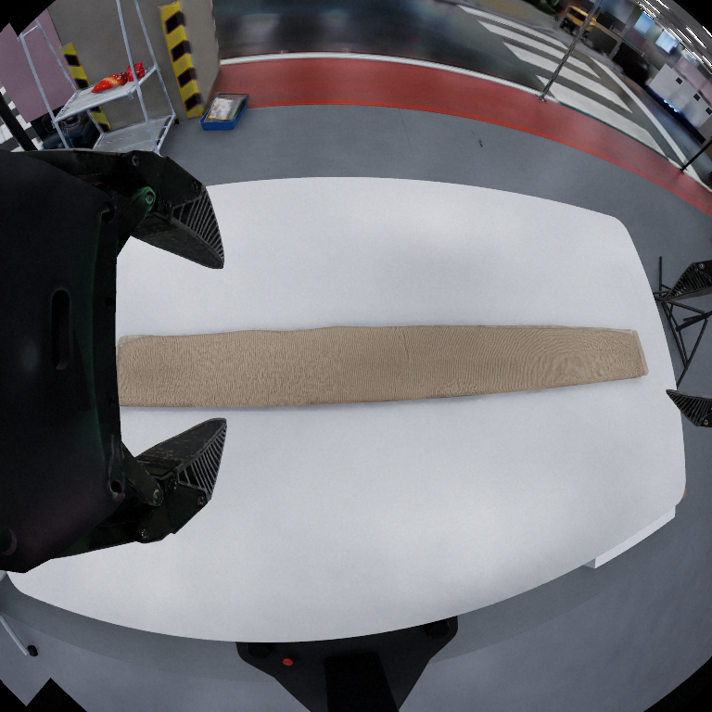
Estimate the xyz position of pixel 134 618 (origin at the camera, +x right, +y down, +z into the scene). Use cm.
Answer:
(-27.2, 32.4, 25.1)

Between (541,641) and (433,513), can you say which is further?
(541,641)

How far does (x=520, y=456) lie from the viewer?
0.363 meters

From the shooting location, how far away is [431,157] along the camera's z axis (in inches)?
61.28

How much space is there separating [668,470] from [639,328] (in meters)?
0.271

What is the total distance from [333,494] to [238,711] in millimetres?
1451

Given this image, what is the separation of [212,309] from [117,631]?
1.497 m

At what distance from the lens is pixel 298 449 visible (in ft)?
1.107

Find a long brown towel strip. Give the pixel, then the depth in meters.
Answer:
(409, 370), 0.357 meters

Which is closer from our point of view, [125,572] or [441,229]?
[125,572]

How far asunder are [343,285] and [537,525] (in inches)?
15.47

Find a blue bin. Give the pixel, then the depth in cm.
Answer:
(228, 107), 139.9 cm

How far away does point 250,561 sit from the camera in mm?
298

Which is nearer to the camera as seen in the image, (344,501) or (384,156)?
(344,501)

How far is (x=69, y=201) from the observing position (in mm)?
46

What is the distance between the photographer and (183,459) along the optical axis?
0.122 m

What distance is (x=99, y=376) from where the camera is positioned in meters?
0.061

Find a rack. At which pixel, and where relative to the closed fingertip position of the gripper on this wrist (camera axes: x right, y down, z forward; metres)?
(82, 104), offset (-1.304, -1.267, 0.715)

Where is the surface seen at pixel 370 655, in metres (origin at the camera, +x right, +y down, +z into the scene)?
(0.038, 0.790, 0.621)

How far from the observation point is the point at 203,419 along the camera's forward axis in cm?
33.2
